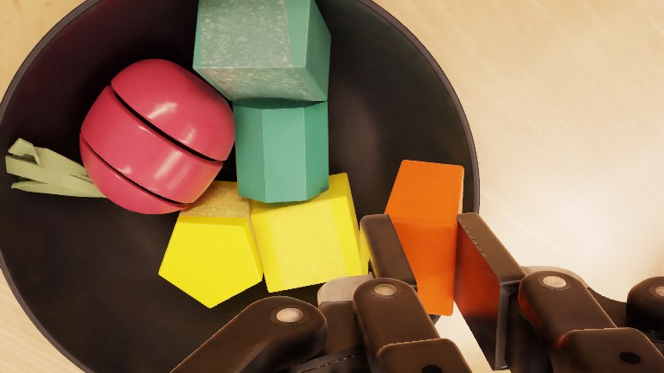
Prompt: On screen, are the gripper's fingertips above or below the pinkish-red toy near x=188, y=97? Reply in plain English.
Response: The gripper's fingertips appear below the pinkish-red toy near x=188, y=97 in the image.

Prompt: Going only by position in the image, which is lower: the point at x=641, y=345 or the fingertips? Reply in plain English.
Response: The point at x=641, y=345 is lower in the image.

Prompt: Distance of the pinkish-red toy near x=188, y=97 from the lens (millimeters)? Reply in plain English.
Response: 231mm or so.

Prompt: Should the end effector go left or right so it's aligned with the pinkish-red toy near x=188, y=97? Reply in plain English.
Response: Left, that's it.

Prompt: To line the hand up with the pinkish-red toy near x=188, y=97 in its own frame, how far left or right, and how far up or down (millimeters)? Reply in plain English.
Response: Move the gripper 66mm to the left and 24mm up.

